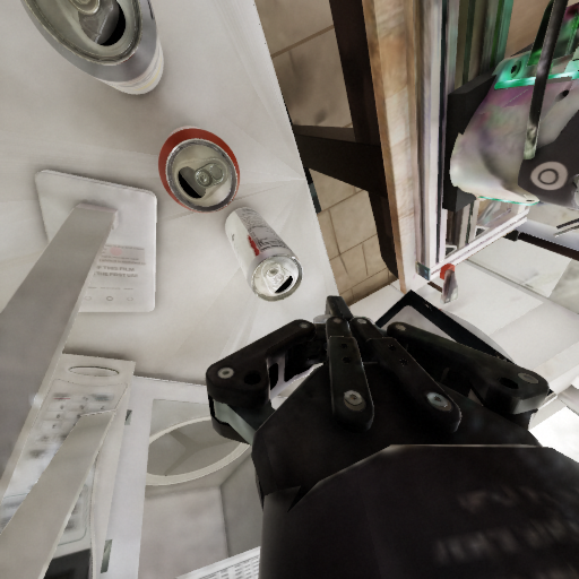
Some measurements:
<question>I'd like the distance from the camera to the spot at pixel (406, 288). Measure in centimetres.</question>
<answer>~57.9 cm</answer>
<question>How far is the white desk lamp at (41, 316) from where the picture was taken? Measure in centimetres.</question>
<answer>~14.5 cm</answer>
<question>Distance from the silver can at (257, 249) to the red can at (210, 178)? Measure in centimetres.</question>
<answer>~7.1 cm</answer>
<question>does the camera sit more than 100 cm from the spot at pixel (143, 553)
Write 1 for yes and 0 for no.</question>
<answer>0</answer>
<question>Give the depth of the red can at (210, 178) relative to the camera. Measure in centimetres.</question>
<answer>~18.9 cm</answer>
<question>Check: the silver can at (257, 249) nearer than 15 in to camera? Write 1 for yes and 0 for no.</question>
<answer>1</answer>
